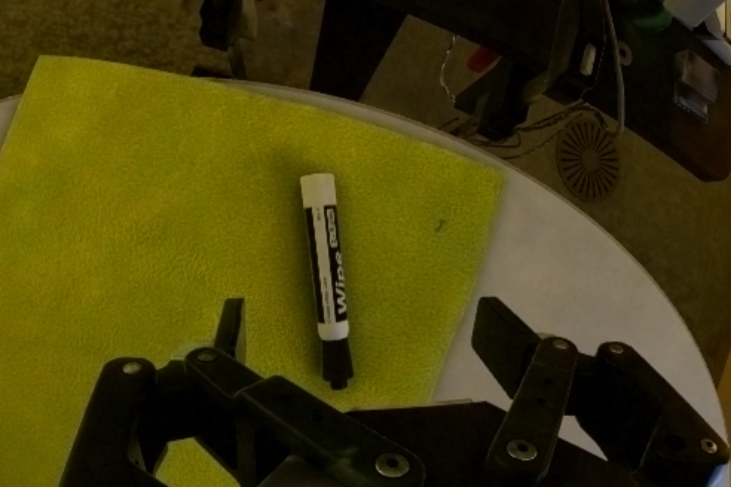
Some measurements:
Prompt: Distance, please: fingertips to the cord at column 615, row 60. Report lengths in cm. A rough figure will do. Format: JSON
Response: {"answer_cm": 24}

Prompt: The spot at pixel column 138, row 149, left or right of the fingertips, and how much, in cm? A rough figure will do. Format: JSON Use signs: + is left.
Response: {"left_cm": 11}

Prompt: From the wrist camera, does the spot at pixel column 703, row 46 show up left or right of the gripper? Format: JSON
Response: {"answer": "right"}

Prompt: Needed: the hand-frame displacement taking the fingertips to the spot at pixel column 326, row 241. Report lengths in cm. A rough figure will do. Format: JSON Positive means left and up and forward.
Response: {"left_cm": 0, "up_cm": 0, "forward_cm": 8}

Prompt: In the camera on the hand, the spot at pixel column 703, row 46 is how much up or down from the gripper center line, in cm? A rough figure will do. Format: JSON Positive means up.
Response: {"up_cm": 16}

